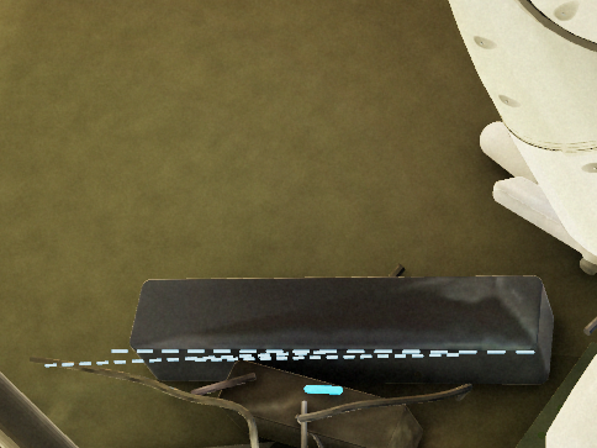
**What's the distance to the long dark rectangular block at (357, 347) from the camera position?**
Its depth is about 4.0 ft.

**What's the distance to the point at (79, 301) from the camera position?**
Its depth is about 4.6 ft.

**What's the distance to the point at (212, 354) from the camera position?**
Its depth is about 4.1 ft.

**What's the distance to the point at (553, 317) from the camera position?**
Its depth is about 4.1 ft.

**What's the distance to the point at (336, 398) from the camera position?**
Its depth is about 4.0 ft.

**What's the distance to the point at (42, 406) from the camera position?**
Its depth is about 4.4 ft.

